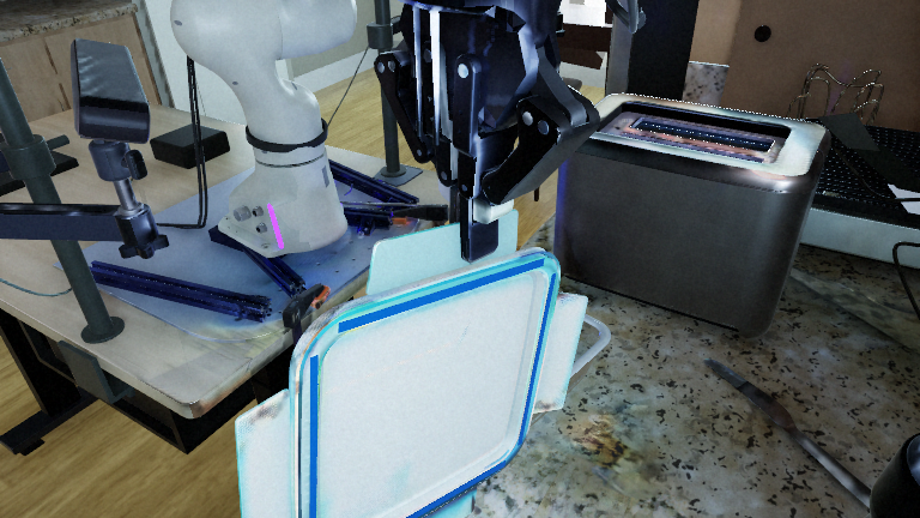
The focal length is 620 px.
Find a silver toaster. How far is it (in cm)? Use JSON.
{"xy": [690, 218], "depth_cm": 65.5}
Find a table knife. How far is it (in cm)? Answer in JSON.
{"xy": [865, 492], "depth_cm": 52.6}
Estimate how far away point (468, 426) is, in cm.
39.4
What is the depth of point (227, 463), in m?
1.711
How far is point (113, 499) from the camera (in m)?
1.625
